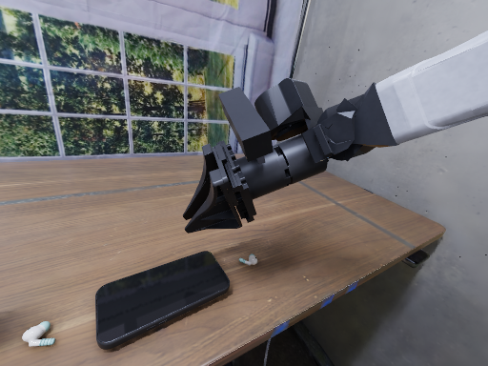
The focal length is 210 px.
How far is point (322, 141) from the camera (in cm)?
20.6
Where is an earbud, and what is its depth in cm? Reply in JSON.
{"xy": [31, 334], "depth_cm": 23.3}
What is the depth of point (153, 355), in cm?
24.0
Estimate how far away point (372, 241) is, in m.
0.500
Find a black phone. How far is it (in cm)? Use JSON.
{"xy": [143, 292], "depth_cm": 29.0}
